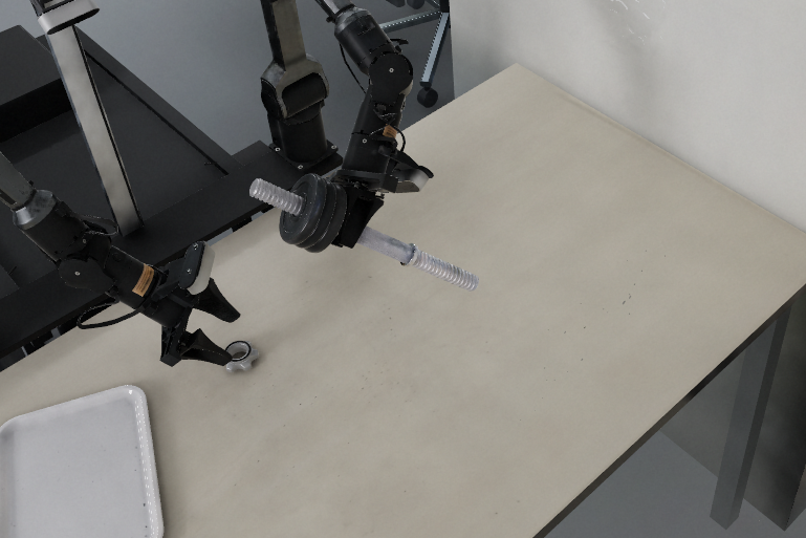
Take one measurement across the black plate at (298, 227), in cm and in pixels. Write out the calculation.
Actual size ≈ 9.3 cm
Edge pixels: (288, 244), (317, 175)
Size in the image = √((317 − 288)² + (244 − 175)²) = 75 px
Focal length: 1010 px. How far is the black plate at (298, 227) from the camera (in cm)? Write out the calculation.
Depth = focal length × actual size / size in the image = 1010 × 9.3 / 75 = 125.2 cm
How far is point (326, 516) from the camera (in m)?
1.228
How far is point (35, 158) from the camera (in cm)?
176.6
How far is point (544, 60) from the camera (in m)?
1.860
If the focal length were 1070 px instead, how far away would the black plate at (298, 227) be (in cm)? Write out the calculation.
Depth = focal length × actual size / size in the image = 1070 × 9.3 / 75 = 132.7 cm
